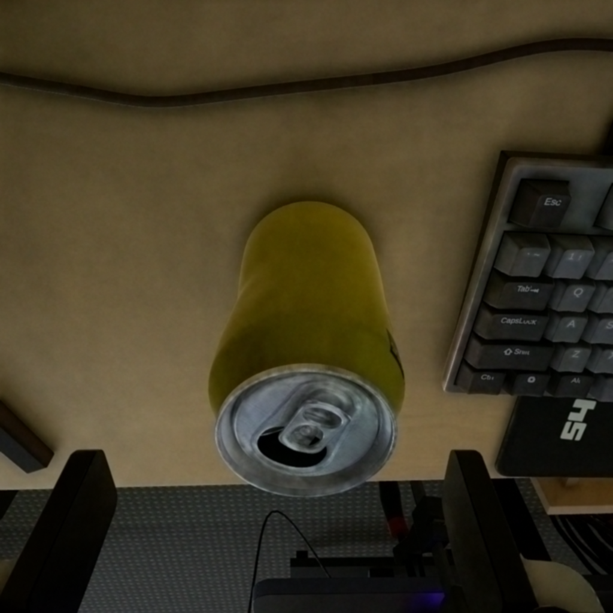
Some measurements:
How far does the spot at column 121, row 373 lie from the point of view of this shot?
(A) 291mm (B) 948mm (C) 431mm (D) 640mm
(A)
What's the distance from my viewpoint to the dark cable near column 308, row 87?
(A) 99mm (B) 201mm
(B)
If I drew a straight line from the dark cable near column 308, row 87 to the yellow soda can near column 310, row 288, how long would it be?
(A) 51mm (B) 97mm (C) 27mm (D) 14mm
(B)
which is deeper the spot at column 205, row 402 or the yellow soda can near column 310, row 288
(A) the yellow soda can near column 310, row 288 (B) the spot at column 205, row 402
(B)
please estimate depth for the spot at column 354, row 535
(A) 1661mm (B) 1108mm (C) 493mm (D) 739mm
(A)
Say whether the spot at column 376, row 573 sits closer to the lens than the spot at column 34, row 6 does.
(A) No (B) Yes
(A)
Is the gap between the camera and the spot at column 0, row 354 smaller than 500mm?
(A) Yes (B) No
(A)
